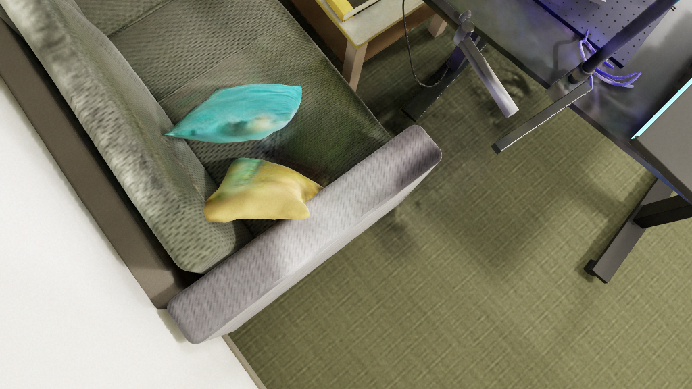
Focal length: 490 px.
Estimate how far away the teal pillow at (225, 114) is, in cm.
122.3
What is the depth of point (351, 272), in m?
1.790
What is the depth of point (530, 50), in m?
1.215
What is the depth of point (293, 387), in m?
1.685
